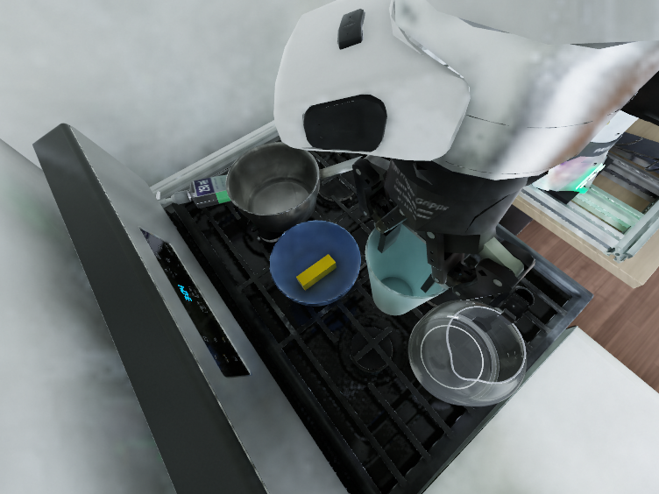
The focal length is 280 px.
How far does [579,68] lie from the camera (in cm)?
7.0

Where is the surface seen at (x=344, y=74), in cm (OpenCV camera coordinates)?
(0.5, -5.7, 9.5)

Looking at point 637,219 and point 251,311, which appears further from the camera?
point 637,219

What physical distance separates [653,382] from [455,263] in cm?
181.0

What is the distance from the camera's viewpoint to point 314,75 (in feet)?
0.330

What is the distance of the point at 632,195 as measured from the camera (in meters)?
0.728

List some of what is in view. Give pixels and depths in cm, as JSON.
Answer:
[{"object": "steel saucepan", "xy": [269, 195], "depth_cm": 67.1}, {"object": "glass coffee kettle", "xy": [464, 360], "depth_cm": 47.8}, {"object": "blue bowl", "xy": [315, 236], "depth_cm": 58.4}]

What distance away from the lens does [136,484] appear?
28.1cm

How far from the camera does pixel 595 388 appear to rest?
481 mm

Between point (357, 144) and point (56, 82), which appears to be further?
point (56, 82)

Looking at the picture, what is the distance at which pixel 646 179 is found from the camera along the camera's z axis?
27.74 inches

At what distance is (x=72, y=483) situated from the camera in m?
0.228

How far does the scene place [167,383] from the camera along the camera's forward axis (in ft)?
0.864

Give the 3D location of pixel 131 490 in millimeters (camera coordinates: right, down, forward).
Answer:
(-197, 243, 272)

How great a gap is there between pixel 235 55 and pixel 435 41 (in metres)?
0.704

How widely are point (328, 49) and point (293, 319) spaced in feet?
1.767

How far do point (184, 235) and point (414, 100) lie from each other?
26.58 inches

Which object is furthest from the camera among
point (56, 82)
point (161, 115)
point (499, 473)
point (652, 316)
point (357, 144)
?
point (652, 316)
